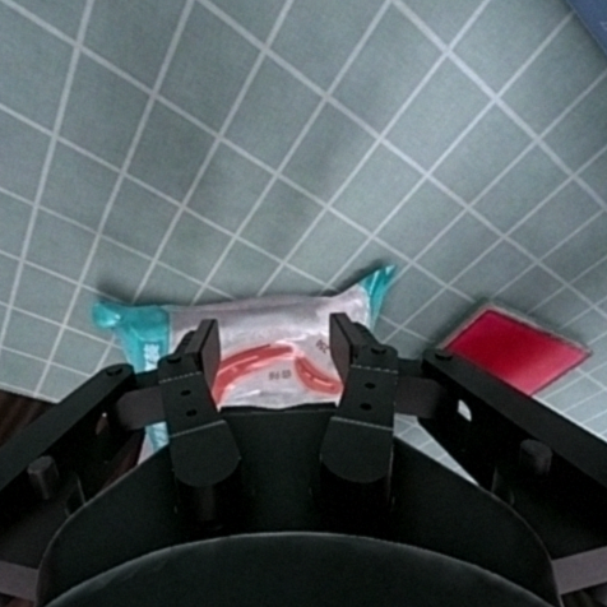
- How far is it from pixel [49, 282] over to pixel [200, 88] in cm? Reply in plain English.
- Looks like 16.9 cm.
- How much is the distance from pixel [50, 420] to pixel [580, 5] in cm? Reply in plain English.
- Around 26.3 cm, point to point.
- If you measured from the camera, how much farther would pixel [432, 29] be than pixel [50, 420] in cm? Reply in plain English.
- Around 8.8 cm deeper.
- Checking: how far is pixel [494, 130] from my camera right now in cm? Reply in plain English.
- 20.2 cm from the camera.
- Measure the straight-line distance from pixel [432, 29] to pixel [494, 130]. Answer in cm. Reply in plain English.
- Roughly 6.5 cm.
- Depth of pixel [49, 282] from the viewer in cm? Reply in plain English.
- Approximately 21.3 cm.
